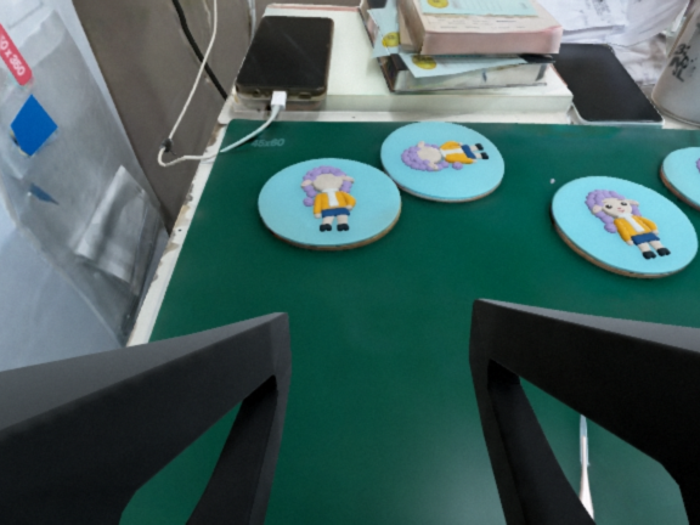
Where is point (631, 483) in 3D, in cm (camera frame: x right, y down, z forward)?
(12.6, 9.9, 19.6)

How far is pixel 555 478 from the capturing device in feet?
0.22

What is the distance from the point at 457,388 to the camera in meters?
0.23

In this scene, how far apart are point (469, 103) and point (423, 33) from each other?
0.247ft

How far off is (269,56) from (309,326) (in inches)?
11.40

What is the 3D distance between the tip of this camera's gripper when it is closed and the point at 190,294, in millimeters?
194

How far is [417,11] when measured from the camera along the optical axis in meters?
0.40

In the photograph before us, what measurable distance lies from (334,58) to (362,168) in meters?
0.17

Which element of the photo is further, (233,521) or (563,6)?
(563,6)

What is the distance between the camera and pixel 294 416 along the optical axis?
218 mm

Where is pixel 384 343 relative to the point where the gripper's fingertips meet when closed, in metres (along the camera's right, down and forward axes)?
(0.013, 0.029, 0.150)

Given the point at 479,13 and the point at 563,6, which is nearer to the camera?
the point at 479,13

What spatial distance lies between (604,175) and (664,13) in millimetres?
259

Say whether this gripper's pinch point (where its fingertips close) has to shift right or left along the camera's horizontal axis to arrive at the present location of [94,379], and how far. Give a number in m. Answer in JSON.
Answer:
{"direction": "left", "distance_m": 0.027}

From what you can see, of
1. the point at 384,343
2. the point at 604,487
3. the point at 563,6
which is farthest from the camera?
the point at 563,6

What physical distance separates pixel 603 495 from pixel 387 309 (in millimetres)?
135

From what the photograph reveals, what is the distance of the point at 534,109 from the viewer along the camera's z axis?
41.7 cm

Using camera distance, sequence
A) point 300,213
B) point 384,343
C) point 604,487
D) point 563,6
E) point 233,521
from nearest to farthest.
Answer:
point 233,521, point 604,487, point 384,343, point 300,213, point 563,6

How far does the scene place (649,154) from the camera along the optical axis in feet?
1.21

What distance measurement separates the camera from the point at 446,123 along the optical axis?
1.270ft

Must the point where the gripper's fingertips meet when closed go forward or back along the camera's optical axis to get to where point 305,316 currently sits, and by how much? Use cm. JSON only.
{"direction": "forward", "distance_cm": 16.2}

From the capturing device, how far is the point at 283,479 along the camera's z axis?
19.9 cm

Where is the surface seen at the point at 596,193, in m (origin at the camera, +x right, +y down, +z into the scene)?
(0.179, -0.050, 0.319)

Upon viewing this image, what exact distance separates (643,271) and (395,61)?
26.1cm

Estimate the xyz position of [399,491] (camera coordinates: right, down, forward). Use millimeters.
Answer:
(22, 100, 195)

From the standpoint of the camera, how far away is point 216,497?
0.07 m
